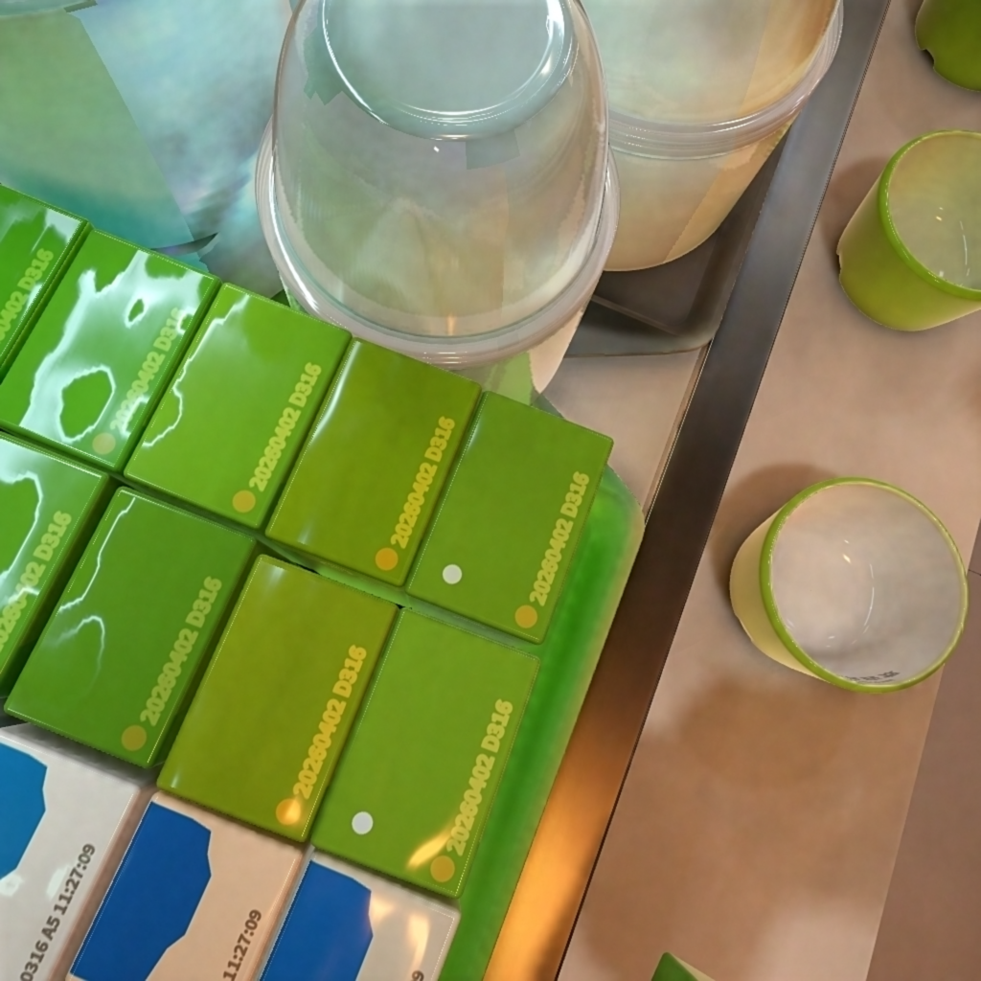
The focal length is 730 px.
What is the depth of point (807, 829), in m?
0.416
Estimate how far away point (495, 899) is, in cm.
27.3
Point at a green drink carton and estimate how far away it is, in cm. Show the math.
Pixel: (301, 630)
Edge pixels: (231, 816), (324, 576)
Size in pixels = √((324 − 231)² + (816 − 576)²) = 257 px
True size ≈ 6.5 cm
Distance = focal length × true size / size in pixels = 730 × 6.5 / 257 = 18.5 cm
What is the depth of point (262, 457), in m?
0.207
